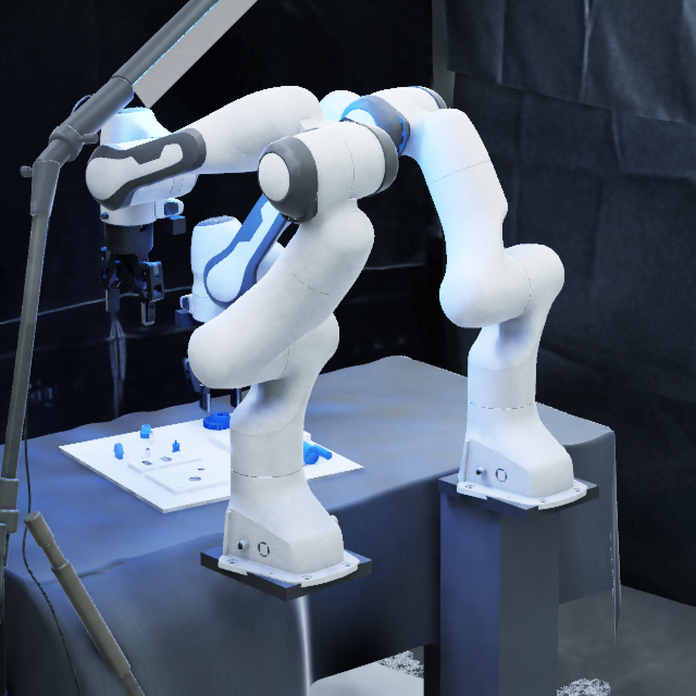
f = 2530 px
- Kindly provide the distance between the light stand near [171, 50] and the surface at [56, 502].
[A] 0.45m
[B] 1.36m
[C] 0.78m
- C
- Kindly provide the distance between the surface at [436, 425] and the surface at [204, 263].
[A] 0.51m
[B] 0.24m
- A
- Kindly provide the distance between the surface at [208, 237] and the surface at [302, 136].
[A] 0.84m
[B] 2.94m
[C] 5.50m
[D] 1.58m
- A
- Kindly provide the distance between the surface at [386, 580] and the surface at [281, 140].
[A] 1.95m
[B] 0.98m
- B
